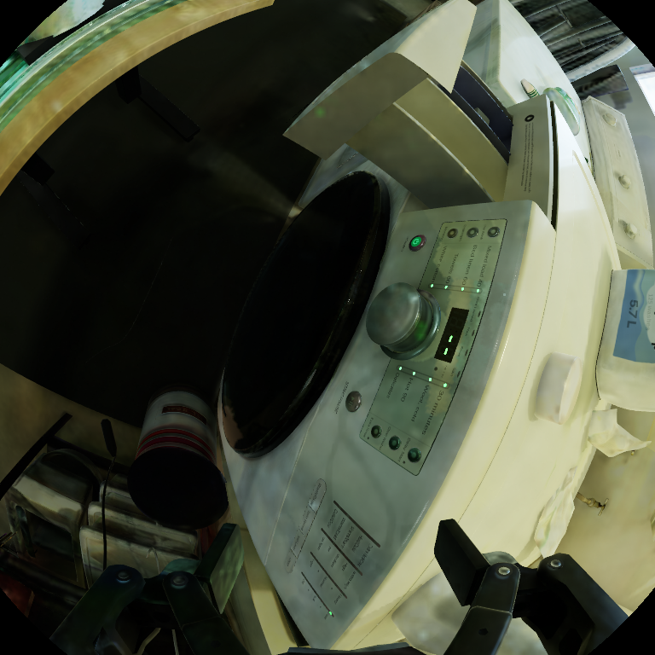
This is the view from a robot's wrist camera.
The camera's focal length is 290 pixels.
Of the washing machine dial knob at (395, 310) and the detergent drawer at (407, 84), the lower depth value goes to the detergent drawer.
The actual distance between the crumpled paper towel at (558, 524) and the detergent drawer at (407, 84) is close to 64.9 cm.
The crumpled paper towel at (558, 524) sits 31.2 cm from the camera.
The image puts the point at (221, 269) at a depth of 99.5 cm.
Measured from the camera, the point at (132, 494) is 50.0 cm away.
